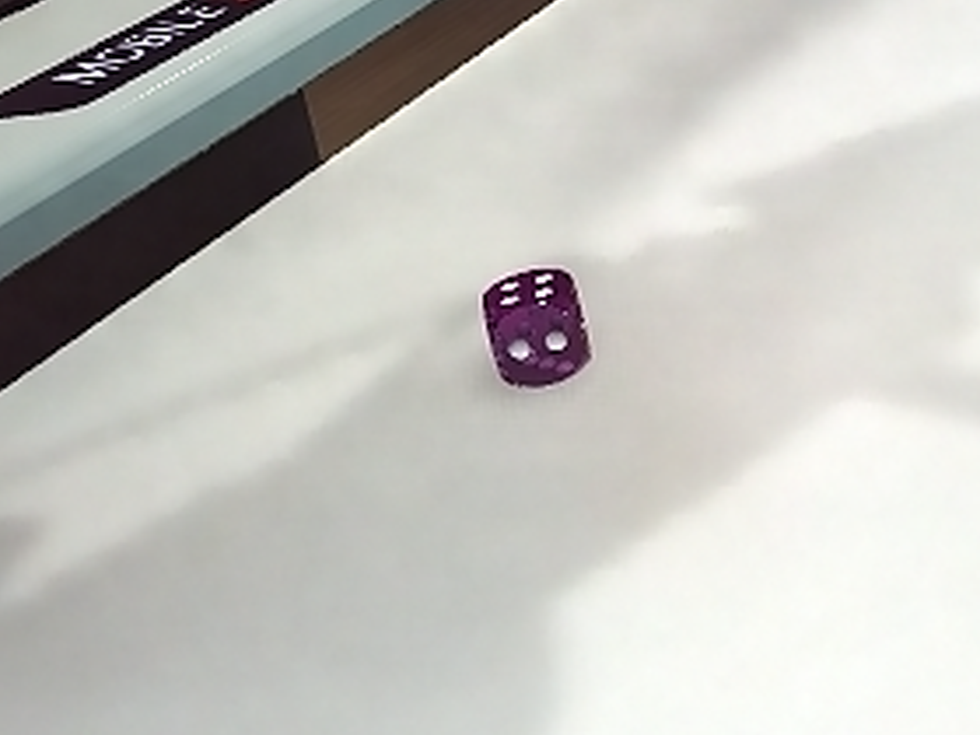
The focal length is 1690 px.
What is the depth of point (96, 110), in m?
0.439
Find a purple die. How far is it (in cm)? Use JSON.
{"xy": [537, 320], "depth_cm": 22.0}
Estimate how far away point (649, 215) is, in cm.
27.4
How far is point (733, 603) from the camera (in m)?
0.172
